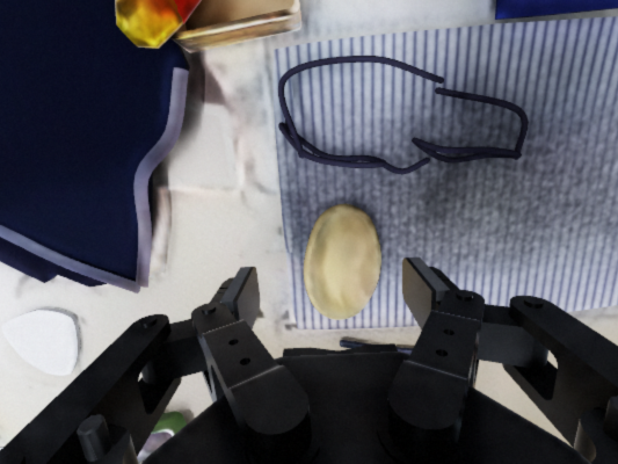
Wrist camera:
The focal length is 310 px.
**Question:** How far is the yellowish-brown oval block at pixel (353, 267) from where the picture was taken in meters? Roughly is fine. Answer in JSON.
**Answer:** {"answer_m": 0.19}

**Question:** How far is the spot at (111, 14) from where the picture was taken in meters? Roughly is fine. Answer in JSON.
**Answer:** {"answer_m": 0.15}

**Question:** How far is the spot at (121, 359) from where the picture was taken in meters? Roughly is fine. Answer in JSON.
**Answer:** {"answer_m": 0.08}

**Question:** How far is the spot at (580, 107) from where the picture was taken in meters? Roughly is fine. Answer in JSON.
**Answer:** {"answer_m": 0.17}

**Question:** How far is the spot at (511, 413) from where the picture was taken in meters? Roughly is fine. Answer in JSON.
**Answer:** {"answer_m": 0.06}

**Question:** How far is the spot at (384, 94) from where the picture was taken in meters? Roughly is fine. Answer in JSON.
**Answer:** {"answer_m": 0.17}

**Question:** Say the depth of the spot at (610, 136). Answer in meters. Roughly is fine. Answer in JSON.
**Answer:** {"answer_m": 0.17}

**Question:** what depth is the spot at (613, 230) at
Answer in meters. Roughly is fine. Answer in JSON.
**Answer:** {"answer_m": 0.19}

